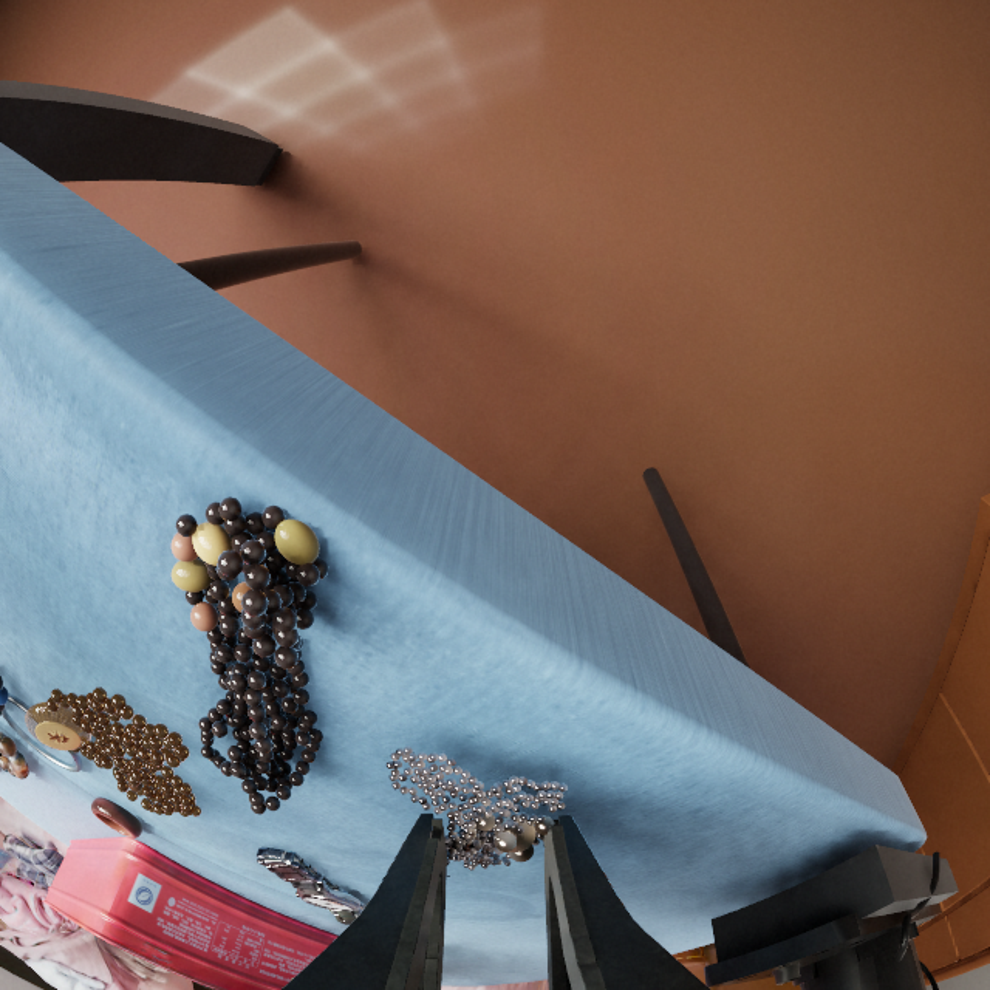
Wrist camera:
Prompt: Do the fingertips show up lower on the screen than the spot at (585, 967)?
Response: no

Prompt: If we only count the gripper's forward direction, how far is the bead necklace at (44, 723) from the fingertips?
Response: 1.0 centimetres

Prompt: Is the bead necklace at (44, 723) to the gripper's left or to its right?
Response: left

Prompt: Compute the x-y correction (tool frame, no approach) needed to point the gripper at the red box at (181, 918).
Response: 18.3 centimetres to the left, then 19.3 centimetres down

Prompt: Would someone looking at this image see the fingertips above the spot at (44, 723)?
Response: no

